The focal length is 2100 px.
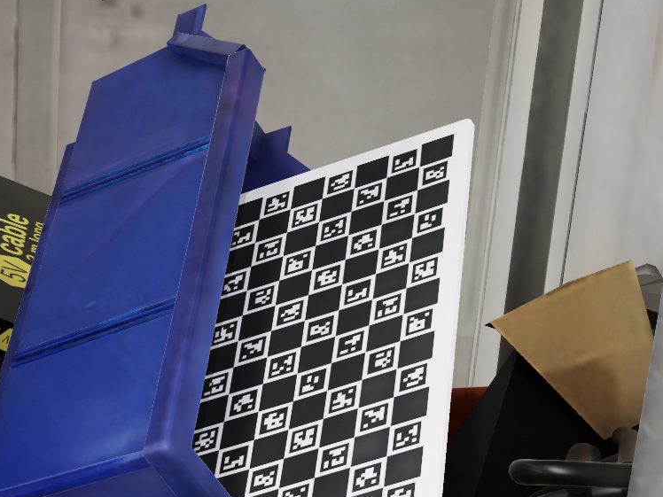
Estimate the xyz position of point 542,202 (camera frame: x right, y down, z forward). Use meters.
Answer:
(0.137, -0.030, 1.360)

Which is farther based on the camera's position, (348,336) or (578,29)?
(578,29)

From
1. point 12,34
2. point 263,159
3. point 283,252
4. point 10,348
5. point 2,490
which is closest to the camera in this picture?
point 2,490

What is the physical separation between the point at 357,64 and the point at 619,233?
2.094 ft

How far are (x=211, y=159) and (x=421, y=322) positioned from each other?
0.135 metres

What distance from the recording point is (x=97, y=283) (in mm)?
1063

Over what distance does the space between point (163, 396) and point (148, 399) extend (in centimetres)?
3.4

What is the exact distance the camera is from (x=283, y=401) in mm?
1076

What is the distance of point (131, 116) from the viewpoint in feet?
3.811

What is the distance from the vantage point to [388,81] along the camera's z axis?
1984mm

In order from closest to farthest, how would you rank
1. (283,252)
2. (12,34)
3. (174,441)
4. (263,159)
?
(174,441)
(283,252)
(263,159)
(12,34)

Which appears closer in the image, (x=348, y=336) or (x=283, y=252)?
(x=348, y=336)

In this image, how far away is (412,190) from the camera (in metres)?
1.153

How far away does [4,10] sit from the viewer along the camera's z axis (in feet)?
6.387

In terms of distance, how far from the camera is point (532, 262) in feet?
4.523

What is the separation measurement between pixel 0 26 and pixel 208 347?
104.0cm

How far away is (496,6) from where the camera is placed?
1952 mm

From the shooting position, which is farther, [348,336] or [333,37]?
[333,37]

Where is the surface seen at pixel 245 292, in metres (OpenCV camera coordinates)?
(-0.047, 0.024, 1.156)

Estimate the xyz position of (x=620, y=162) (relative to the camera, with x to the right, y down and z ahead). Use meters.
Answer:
(0.192, -0.057, 1.392)

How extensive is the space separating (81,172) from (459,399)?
270 millimetres

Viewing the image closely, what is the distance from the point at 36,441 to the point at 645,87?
1.671ft

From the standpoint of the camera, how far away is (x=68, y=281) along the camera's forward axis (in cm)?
107.8
